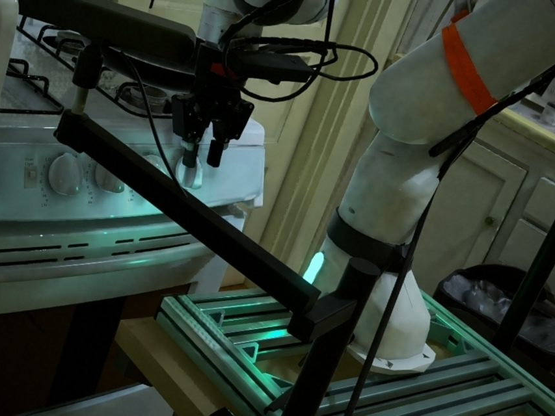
In this picture, how far from the camera is the knob at (71, 171)? No need to be exact.
~1.1 meters
Length of the straight line joining the spot at pixel (220, 339) and the stove grate at (21, 75)? No need to be exact.
~0.4 meters
what depth is the spot at pixel (351, 132) at
No need to be exact.
~2.7 meters
